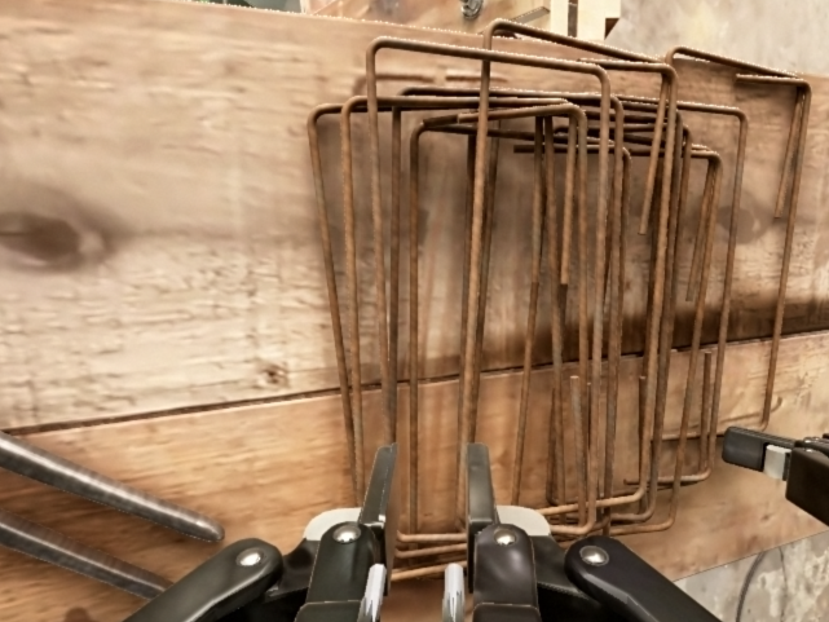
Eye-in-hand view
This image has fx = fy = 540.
Which way should the end effector shift to line up with the rusty stirrup at x=384, y=42, left or right?
left
Which way should the end effector shift to line up with point x=146, y=563, left or right?
left
Which way should the end effector shift to line up with point x=788, y=207, left or right?
right
Which way should the end effector shift to line up with point x=753, y=159, left or right?
right
What is the projected distance from the fingertips to the rusty stirrup at x=384, y=42 along the approach direction? (Unit: cm) Leave out the unit.
10.1
